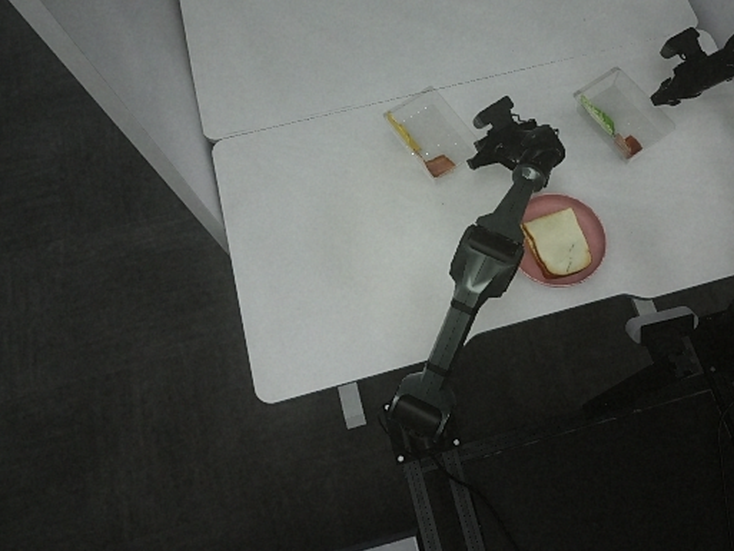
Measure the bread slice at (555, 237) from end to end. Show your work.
Real size ≈ 13.4 cm
Opposite edges: (546, 215), (571, 274)
Size in pixels = √((571 − 546)² + (274 − 215)²) = 64 px
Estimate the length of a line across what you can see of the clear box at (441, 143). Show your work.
Real size ≈ 19.9 cm
Opposite edges: (406, 99), (462, 170)
Size in pixels = √((462 − 406)² + (170 − 99)²) = 90 px
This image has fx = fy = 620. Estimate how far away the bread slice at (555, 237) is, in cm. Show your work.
Distance = focal length × real size / size in pixels = 620 × 13.4 / 64 = 129.8 cm
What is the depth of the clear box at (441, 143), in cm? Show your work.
Distance = focal length × real size / size in pixels = 620 × 19.9 / 90 = 137.1 cm
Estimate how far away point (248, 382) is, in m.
1.943
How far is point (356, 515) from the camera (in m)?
1.815
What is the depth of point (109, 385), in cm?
193.5
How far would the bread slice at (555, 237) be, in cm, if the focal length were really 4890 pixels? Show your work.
Distance = focal length × real size / size in pixels = 4890 × 13.4 / 64 = 1023.8 cm
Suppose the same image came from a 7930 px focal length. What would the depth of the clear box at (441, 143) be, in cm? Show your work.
Distance = focal length × real size / size in pixels = 7930 × 19.9 / 90 = 1753.4 cm
